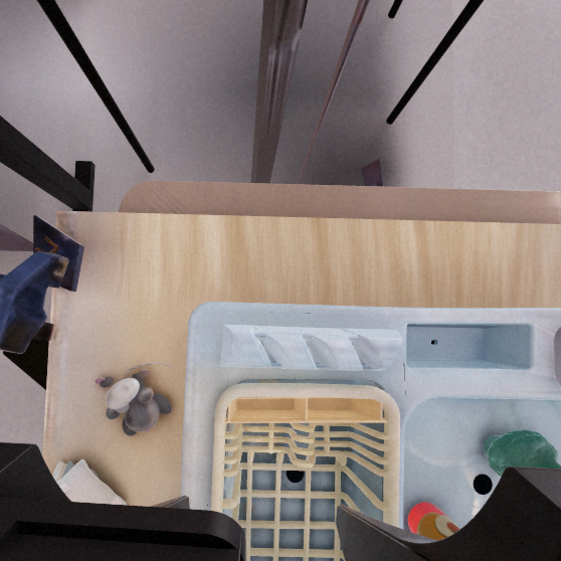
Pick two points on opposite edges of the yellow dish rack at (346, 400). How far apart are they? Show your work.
True size ≈ 13.1 cm
Edges: (211, 501), (399, 507)
Apparent size = √((399 − 211)² + (507 − 501)²) = 188 px
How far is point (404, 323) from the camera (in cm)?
20.4
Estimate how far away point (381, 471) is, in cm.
19.3
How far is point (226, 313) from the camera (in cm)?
20.4
